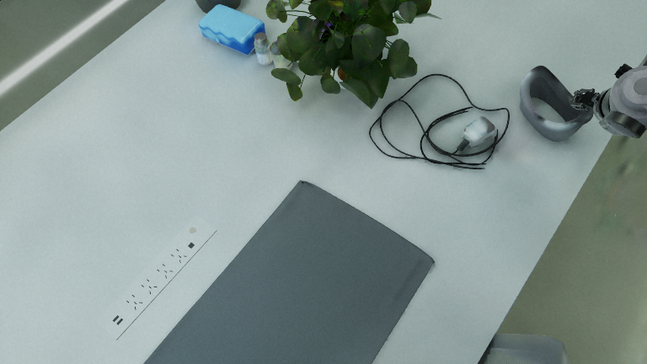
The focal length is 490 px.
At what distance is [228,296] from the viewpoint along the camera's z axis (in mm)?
976

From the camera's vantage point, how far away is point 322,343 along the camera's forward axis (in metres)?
0.921

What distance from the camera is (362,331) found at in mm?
928

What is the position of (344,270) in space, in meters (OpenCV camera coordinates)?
(0.042, 0.177, 0.990)

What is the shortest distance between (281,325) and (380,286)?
0.206m

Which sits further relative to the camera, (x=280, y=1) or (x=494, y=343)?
(x=280, y=1)

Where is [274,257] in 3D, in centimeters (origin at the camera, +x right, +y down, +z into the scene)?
(-10.1, 15.5, 101.1)

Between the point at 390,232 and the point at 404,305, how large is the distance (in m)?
0.153

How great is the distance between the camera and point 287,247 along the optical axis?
1021 mm

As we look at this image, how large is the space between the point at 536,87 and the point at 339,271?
0.640 metres

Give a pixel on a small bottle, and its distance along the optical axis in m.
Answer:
[261,53], 1.239 m

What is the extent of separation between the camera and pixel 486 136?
109.3cm

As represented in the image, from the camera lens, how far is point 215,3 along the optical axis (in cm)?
134.7

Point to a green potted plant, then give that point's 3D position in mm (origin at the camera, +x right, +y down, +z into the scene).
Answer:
(337,34), at (27, -290, 963)

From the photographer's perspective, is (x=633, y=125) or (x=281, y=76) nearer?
(x=633, y=125)

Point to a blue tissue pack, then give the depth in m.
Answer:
(229, 33), 1.265 m

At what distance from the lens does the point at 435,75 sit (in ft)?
4.017

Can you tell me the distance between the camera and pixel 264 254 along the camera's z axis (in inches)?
40.01

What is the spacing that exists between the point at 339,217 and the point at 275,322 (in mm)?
254

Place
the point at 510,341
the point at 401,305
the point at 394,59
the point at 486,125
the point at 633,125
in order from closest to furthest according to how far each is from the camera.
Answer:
the point at 633,125, the point at 510,341, the point at 401,305, the point at 394,59, the point at 486,125

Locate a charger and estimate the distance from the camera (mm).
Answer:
(483, 130), 1084 mm
